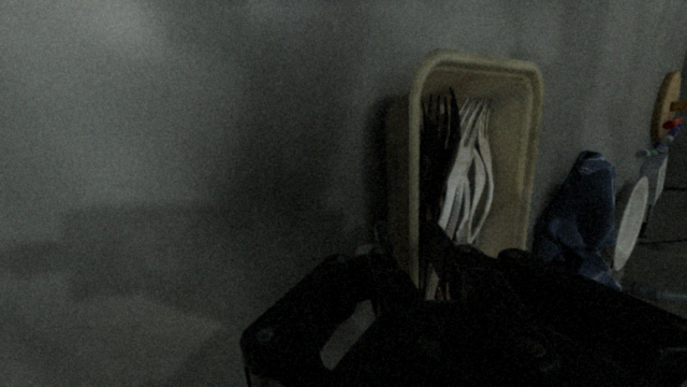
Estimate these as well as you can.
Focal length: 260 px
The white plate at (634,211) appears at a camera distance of 670 millimeters.
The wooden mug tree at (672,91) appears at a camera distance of 631 millimeters.
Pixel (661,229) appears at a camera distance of 1299 millimeters.
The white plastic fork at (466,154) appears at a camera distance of 207 millimeters.
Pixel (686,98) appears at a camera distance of 1074 millimeters.
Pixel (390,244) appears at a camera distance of 134 millimeters.
